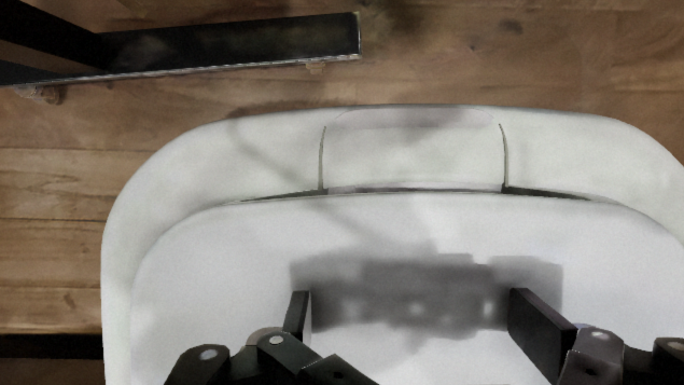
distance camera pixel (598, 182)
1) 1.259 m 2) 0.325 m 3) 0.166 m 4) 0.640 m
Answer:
3
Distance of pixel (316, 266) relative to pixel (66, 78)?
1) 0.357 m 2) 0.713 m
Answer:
2
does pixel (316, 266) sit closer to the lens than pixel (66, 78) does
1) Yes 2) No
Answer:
1
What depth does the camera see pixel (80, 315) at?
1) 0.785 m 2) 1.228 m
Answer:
1
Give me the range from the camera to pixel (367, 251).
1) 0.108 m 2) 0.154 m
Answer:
2
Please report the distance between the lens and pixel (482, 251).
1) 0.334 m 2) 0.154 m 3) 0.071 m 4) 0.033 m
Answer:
2
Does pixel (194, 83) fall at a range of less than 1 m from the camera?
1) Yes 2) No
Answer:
1
